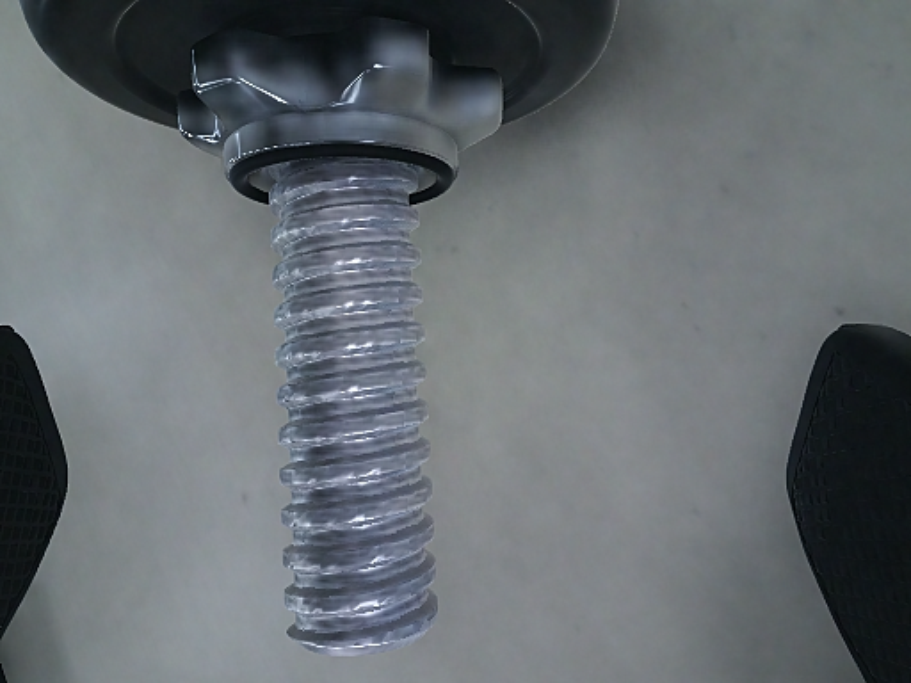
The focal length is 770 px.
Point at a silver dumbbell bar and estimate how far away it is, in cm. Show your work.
Position in the image: (376, 450)
Endpoints: (286, 409), (428, 403)
Span in pixels = √((428 - 286)² + (409 - 403)²) = 142 px
Real span ≈ 2.2 cm
Depth = focal length · real span / span in pixels = 770 · 2.2 / 142 = 11.9 cm
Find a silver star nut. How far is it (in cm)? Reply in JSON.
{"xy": [367, 114], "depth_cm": 11.0}
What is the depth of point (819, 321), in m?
0.125
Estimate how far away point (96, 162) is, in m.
0.272
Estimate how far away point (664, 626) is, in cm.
14.1
